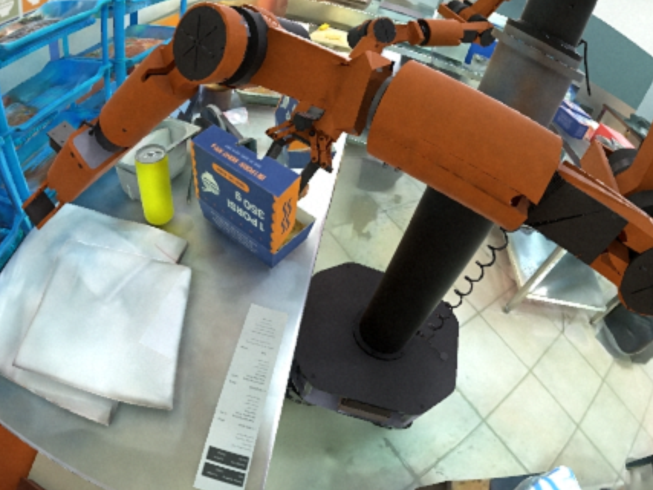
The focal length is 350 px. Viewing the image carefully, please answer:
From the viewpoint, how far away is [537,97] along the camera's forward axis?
1.339 feet

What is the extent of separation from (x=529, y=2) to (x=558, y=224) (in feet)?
1.42

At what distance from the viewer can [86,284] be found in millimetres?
412

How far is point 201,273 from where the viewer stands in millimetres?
505

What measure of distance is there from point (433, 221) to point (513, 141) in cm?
49.7

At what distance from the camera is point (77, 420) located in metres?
0.32

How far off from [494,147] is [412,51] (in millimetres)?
1947

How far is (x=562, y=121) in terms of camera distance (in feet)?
4.70

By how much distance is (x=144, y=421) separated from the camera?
343mm

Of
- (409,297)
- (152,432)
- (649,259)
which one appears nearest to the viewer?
(649,259)

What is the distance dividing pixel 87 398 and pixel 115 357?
6.6 centimetres

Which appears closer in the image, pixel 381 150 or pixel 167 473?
pixel 381 150

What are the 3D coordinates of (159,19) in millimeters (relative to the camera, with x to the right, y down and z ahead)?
(-594, -764, 942)

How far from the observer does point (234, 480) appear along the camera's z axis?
12.72 inches

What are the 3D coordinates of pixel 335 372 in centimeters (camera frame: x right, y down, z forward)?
(2.2, 34.4, 90.3)

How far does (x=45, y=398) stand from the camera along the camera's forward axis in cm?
31.6

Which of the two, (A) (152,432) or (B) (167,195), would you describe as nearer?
(A) (152,432)
